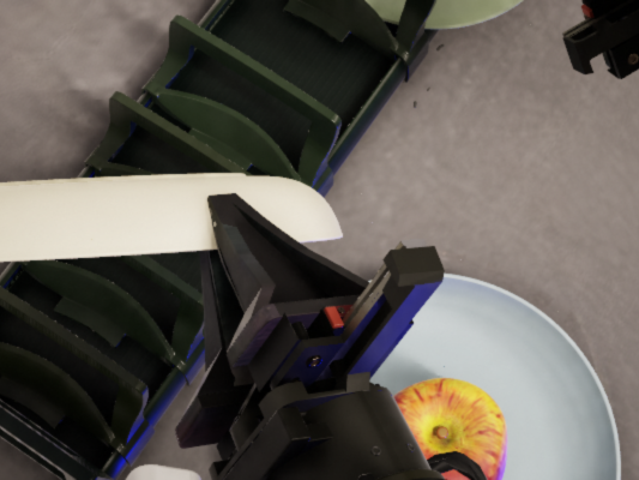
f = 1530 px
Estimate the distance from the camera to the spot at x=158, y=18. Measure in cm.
87.1
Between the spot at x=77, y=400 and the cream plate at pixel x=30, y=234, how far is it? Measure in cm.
26.3
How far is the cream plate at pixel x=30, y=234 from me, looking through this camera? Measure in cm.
52.8
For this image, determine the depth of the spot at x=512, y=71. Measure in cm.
87.9
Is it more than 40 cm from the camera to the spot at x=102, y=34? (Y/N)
Y.
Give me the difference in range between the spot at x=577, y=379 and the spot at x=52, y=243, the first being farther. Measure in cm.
28.2
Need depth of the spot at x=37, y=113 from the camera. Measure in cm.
84.7
